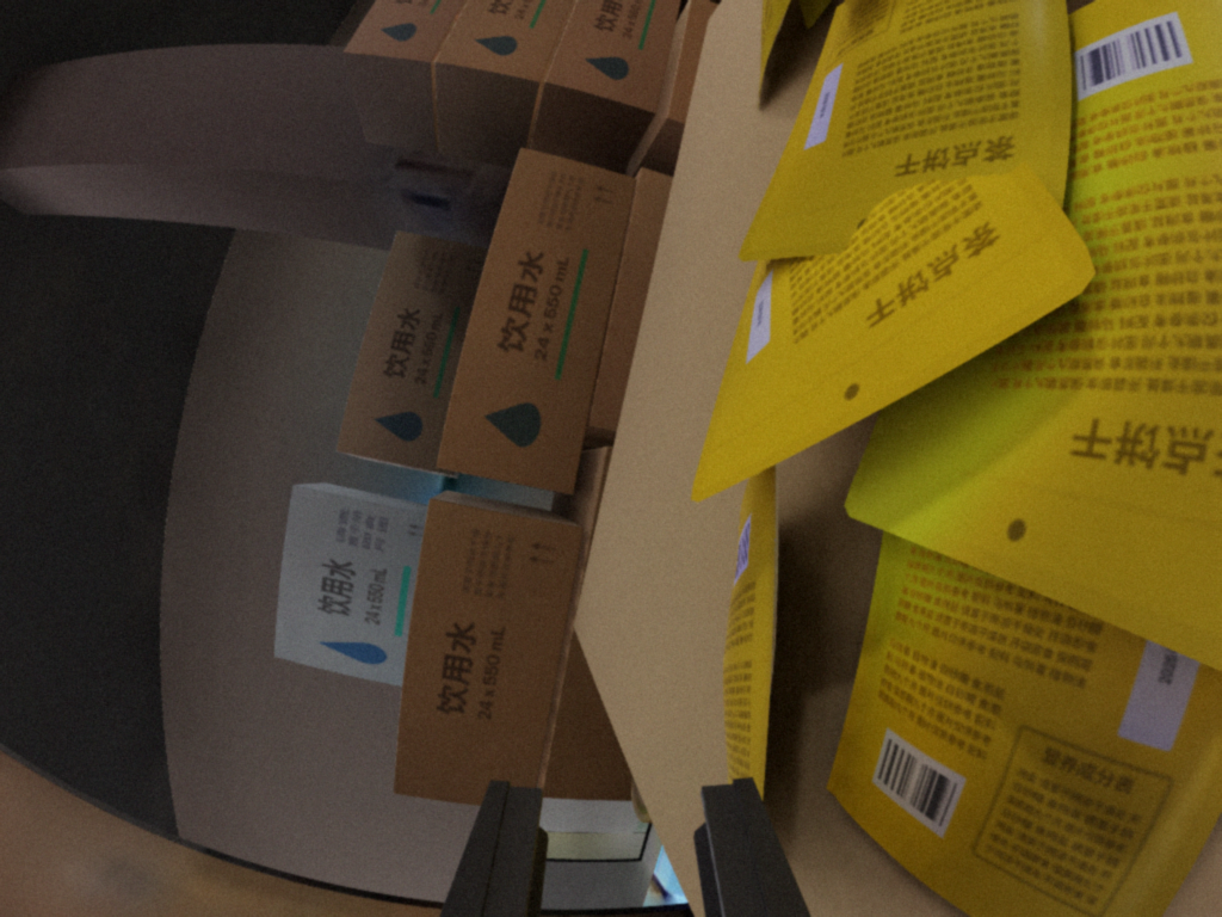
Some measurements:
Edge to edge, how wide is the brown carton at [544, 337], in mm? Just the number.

213

